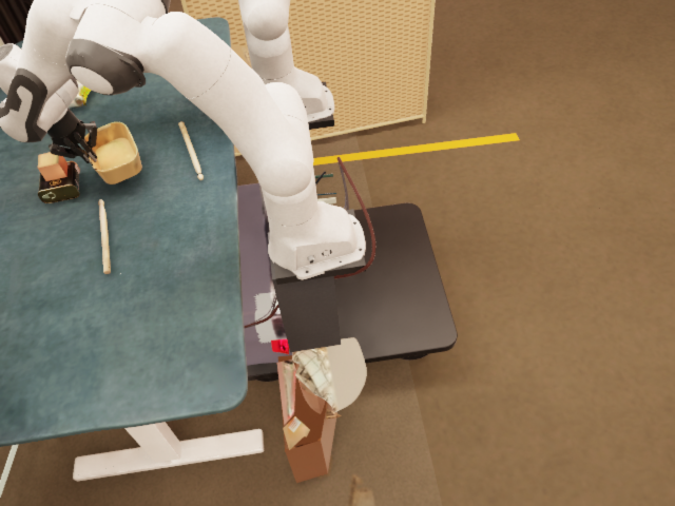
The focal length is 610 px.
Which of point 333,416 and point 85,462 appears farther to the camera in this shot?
point 85,462

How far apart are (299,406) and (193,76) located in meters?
1.27

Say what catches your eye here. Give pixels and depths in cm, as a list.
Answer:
- wooden drumstick (105, 255): 141.9 cm
- tan container (113, 169): 148.4 cm
- black tin can (68, 190): 153.4 cm
- light orange block (46, 167): 150.0 cm

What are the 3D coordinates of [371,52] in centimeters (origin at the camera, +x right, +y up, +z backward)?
(13.5, 79.3, -239.0)

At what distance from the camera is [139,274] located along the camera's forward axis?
139.8 centimetres

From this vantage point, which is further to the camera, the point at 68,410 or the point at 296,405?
the point at 296,405

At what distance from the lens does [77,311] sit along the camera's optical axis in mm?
1346

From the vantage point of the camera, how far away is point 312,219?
127.5 centimetres

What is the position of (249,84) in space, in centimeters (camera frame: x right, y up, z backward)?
(-14.6, 27.9, -100.4)

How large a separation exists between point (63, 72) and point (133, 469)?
124.8 centimetres

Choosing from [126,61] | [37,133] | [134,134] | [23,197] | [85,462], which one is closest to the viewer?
[126,61]

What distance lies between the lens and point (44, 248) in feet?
4.79

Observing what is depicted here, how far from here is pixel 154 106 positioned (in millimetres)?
1764

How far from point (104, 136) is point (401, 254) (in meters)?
1.01

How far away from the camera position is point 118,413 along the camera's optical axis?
1.19 m

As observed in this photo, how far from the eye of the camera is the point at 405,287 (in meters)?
2.00

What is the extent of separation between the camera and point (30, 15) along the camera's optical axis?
97.7cm

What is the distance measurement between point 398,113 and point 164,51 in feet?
6.09
